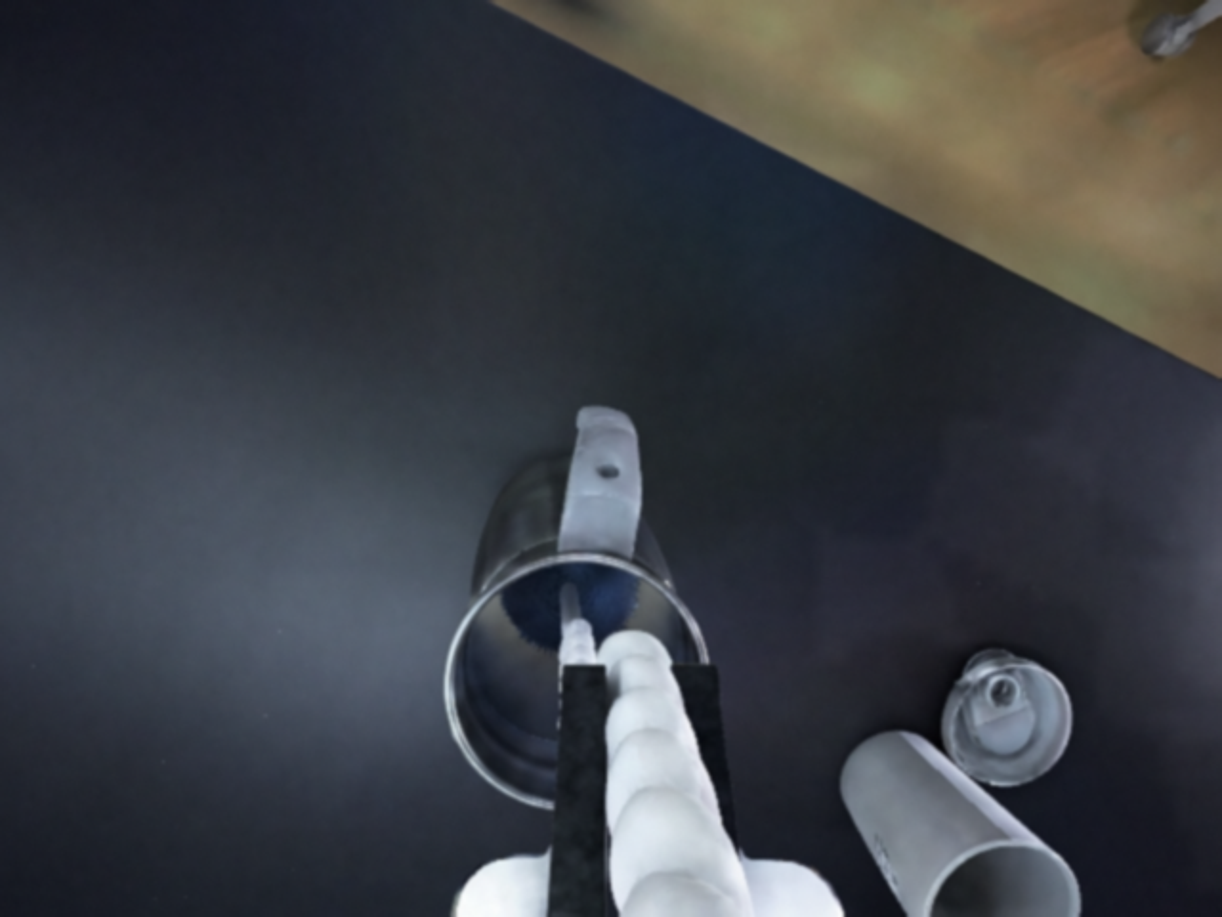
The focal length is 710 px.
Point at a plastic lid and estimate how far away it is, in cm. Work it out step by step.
Location: (1022, 738)
Edge pixels: (978, 779), (1036, 663)
Apparent size = √((1036 − 978)² + (779 − 663)²) = 130 px
Physical size ≈ 8.8 cm
Distance = focal length × physical size / apparent size = 710 × 8.8 / 130 = 48.1 cm
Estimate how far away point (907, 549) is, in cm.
47.2
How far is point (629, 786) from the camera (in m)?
0.080
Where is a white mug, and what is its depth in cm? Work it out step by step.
Location: (927, 822)
Edge pixels: (901, 907), (994, 800)
Apparent size = √((994 − 901)² + (907 − 800)²) = 142 px
Physical size ≈ 7.8 cm
Distance = focal length × physical size / apparent size = 710 × 7.8 / 142 = 39.0 cm
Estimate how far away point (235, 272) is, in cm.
41.7
